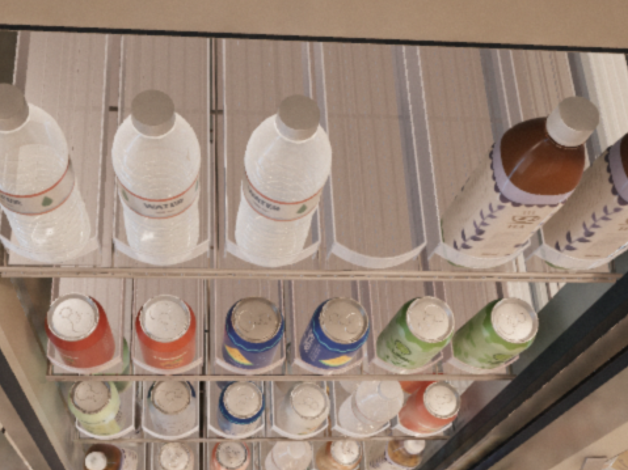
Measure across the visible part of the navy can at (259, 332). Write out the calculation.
True span: about 6.3 cm
Edges: (224, 328), (281, 336)
Span in pixels = sqrt((281 - 224)^2 + (336 - 328)^2) = 58 px
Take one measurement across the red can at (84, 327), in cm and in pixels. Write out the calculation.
True span: about 6.5 cm
Edges: (49, 340), (108, 320)
Span in pixels = sqrt((108 - 49)^2 + (340 - 320)^2) = 62 px
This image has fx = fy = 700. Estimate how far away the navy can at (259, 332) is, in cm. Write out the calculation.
Distance from the camera = focal length * true span / span in pixels = 700 * 6.3 / 58 = 76.0 cm
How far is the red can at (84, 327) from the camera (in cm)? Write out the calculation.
Distance from the camera = focal length * true span / span in pixels = 700 * 6.5 / 62 = 73.4 cm
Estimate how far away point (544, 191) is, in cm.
52.2
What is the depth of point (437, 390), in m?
1.009
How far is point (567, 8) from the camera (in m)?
0.273
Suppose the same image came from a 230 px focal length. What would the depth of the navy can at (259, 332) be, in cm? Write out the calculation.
Distance from the camera = focal length * true span / span in pixels = 230 * 6.3 / 58 = 25.0 cm
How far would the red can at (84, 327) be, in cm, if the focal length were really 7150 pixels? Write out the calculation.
Distance from the camera = focal length * true span / span in pixels = 7150 * 6.5 / 62 = 749.6 cm
